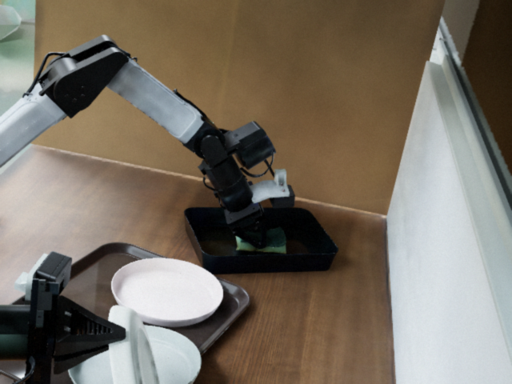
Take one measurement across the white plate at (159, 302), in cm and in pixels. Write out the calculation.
True span ≈ 18.2 cm
Opposite edges: (113, 292), (223, 292)
Span in pixels = 223 - 113 = 110 px
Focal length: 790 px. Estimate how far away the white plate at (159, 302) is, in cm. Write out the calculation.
Distance = focal length × true span / span in pixels = 790 × 18.2 / 110 = 130.7 cm
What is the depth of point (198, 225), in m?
1.552
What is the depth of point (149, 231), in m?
1.517
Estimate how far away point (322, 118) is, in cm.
168.4
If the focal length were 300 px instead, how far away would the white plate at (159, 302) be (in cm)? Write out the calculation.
Distance = focal length × true span / span in pixels = 300 × 18.2 / 110 = 49.6 cm
